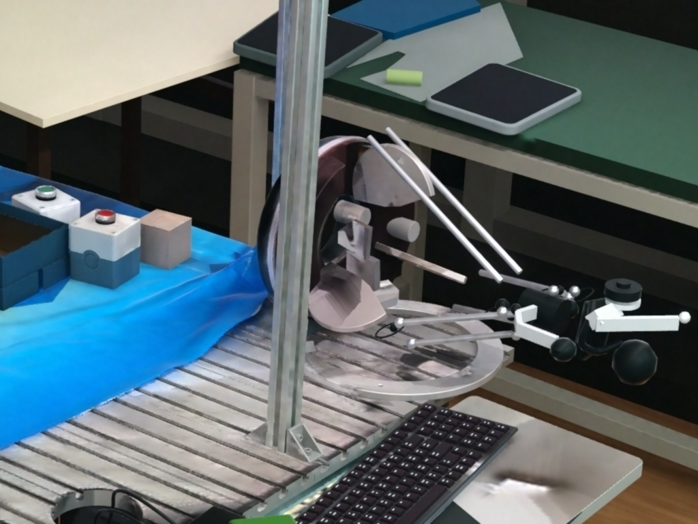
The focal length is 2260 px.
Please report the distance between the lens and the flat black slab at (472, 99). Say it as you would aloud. Three hundred eighty-two centimetres.
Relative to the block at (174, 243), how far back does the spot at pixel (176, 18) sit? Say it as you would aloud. One hundred fourteen centimetres.
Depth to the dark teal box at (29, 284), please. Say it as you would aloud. Three hundred four centimetres.
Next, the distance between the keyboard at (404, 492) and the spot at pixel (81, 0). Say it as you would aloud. Two hundred one centimetres.
